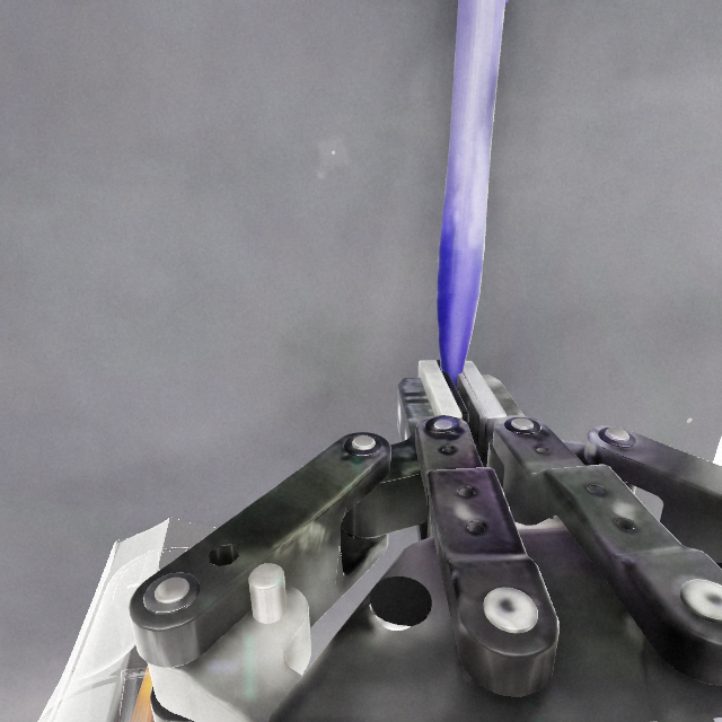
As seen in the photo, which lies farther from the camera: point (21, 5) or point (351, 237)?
Point (351, 237).
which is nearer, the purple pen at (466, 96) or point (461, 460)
Point (461, 460).
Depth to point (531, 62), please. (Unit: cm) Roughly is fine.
16 centimeters.
